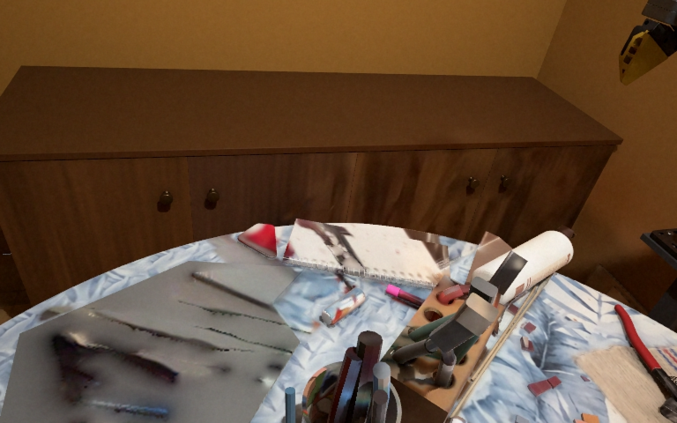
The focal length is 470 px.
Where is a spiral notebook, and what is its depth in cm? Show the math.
Pixel: (364, 251)
Edge pixels: (289, 240), (449, 269)
Size in pixels = √((449 − 289)² + (269 − 240)²) = 163 px
Actual size ≈ 25.3 cm
Depth = focal length × actual size / size in pixels = 470 × 25.3 / 163 = 73.0 cm
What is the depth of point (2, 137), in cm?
103.8
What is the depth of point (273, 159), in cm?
117.4
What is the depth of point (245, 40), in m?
1.470
